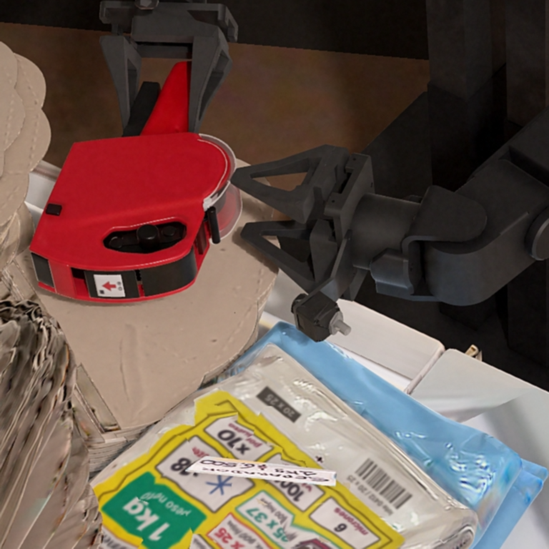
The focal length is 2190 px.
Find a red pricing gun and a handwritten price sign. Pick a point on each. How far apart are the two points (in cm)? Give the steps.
Red pricing gun: at (184, 191), depth: about 167.0 cm
Handwritten price sign: at (289, 472), depth: about 157.7 cm
Difference across the image: about 22.1 cm
Depth difference = 167.0 - 157.7 = 9.3 cm
Straight-line distance = sqrt(difference across the image^2 + depth difference^2) = sqrt(22.1^2 + 9.3^2) = 24.0 cm
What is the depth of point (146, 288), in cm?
164.8
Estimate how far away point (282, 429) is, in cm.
163.8
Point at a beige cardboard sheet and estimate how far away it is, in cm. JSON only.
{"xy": [16, 172], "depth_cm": 192.5}
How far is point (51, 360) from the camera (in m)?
1.394
